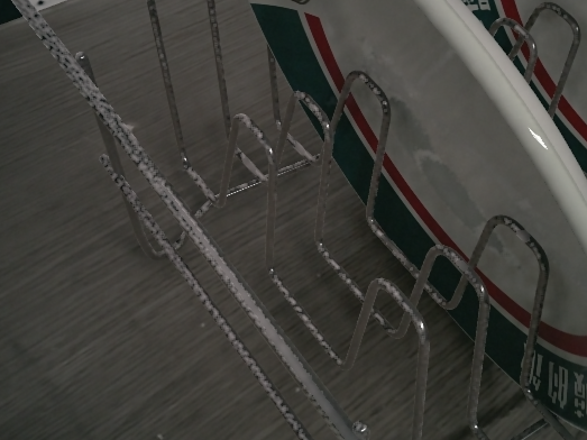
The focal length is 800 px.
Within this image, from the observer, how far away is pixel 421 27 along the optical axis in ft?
0.728

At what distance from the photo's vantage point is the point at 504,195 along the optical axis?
0.246 meters

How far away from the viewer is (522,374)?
273 millimetres

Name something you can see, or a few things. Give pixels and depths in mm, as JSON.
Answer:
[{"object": "metal wire dish rack", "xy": [104, 113], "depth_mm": 230}]

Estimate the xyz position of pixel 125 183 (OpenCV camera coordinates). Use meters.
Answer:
(-0.059, -0.013, 0.285)

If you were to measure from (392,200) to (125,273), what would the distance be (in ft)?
0.382

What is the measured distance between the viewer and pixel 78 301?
0.327 m

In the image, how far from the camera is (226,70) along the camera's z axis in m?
0.434

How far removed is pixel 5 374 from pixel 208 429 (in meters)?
0.079

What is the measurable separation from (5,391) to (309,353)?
11.4 cm

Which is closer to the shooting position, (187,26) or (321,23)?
(321,23)

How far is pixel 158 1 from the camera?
18.63 inches

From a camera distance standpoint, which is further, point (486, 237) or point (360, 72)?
point (360, 72)

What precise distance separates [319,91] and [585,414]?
0.161 metres

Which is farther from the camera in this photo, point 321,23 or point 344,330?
point 344,330

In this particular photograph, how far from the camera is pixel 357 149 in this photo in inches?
13.36

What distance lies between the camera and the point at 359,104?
321 millimetres

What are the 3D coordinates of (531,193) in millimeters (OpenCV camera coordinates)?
(67, -7, 225)
